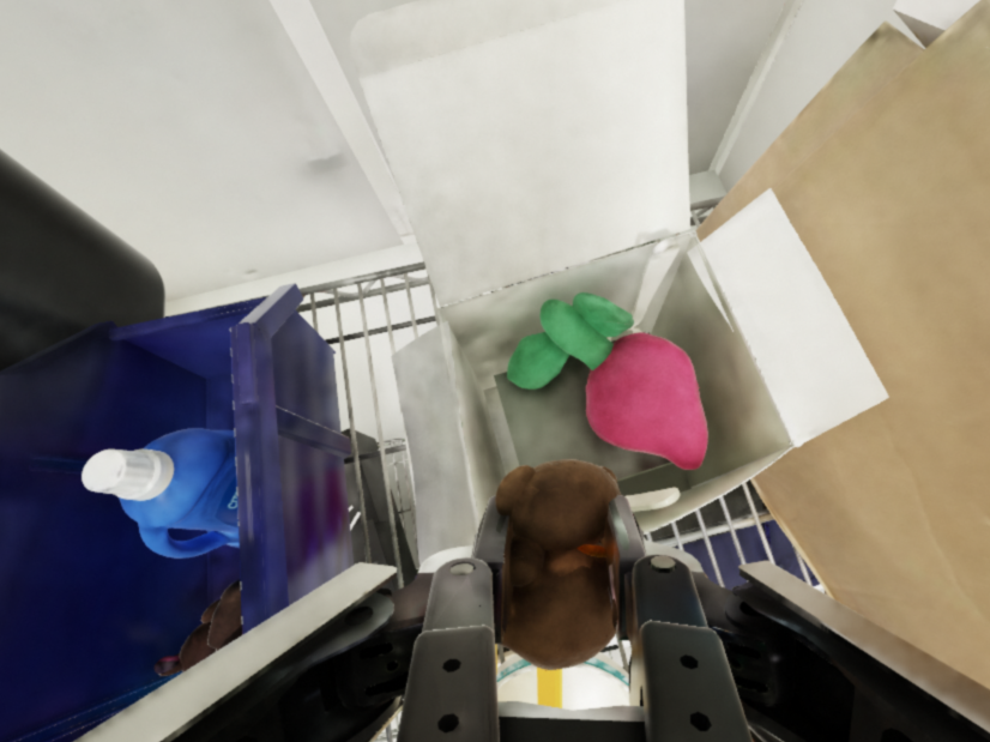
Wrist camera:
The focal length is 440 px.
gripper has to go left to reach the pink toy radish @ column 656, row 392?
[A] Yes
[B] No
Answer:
[B]
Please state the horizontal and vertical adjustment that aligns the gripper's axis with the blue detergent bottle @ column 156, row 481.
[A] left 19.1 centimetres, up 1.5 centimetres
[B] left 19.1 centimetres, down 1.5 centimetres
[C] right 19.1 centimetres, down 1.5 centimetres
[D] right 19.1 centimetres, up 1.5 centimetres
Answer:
[B]
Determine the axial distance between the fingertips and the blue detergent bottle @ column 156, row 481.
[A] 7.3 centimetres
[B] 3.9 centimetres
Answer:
[A]
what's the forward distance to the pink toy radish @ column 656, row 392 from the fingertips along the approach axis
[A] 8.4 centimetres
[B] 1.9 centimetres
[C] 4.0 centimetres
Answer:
[A]
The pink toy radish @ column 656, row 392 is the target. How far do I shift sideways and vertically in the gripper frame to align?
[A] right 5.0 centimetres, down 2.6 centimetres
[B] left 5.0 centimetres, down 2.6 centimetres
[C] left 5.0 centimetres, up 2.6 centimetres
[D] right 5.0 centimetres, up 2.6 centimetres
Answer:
[D]
